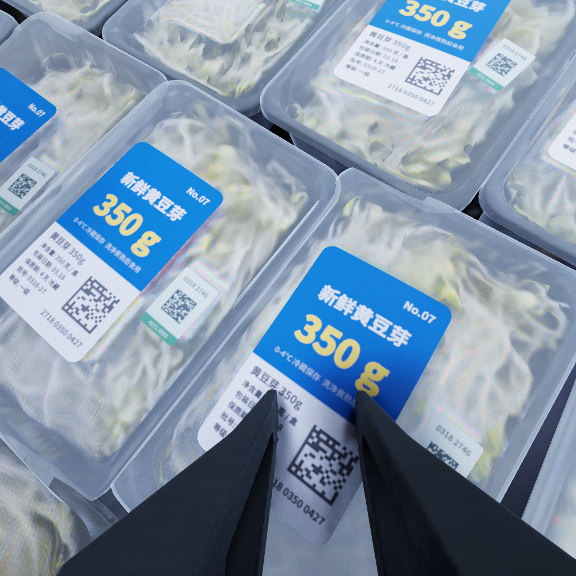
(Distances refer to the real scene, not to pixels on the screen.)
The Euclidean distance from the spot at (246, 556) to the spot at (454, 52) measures 0.23m.
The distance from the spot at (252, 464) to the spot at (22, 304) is 0.13m.
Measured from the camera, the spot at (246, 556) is 0.08m away.
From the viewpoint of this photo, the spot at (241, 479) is 0.06m away.
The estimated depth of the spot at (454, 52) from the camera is 0.16m.
